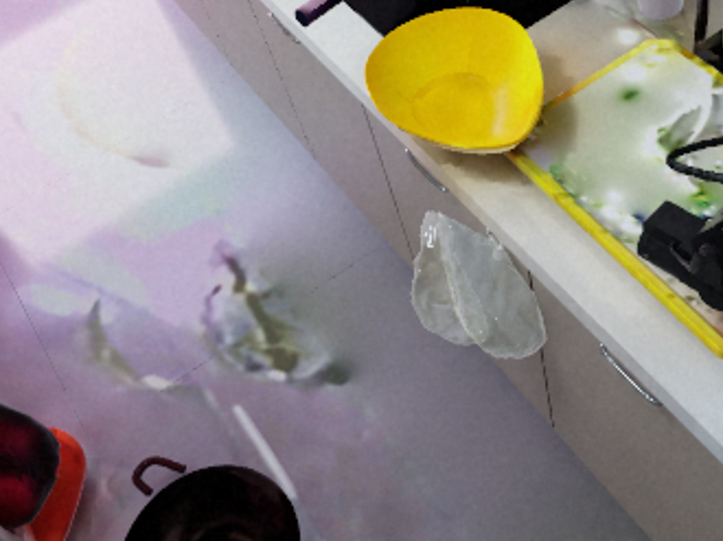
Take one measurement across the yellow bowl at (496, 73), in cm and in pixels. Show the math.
Physical span ≈ 24.4 cm
Opposite edges: (365, 81), (543, 81)
Span in the image = 543 - 365 = 178 px
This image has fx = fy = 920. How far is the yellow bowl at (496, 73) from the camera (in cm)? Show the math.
Distance from the camera = focal length × physical span / span in the image = 920 × 24.4 / 178 = 126.1 cm
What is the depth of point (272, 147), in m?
2.435
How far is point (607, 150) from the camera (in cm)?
120.6
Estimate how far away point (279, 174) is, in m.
2.378
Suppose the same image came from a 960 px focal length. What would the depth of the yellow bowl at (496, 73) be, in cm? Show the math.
Distance from the camera = focal length × physical span / span in the image = 960 × 24.4 / 178 = 131.6 cm
